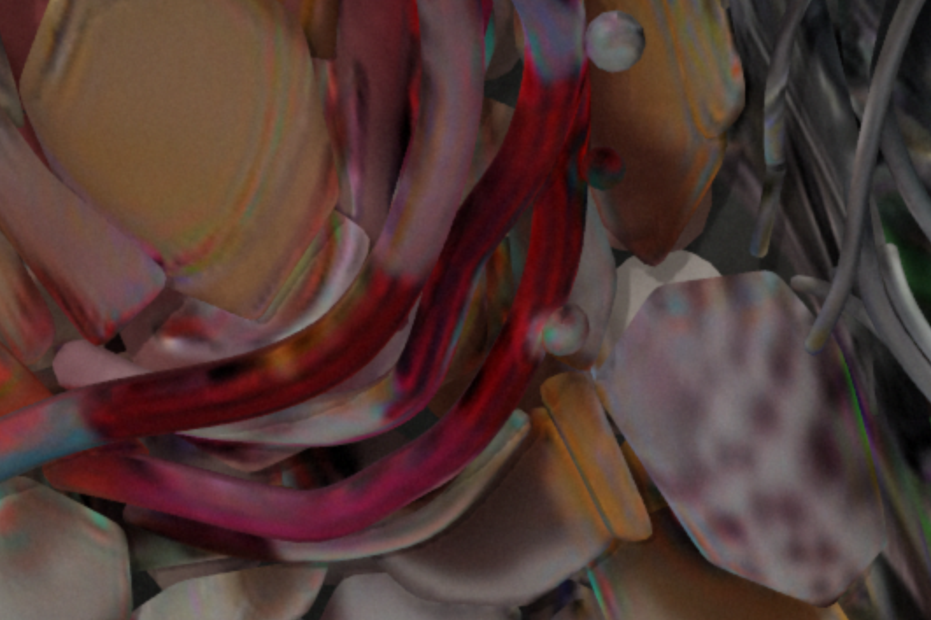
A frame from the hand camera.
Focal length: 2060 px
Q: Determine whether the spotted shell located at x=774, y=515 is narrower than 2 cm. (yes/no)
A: No
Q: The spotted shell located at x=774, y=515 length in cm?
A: ~5.9 cm
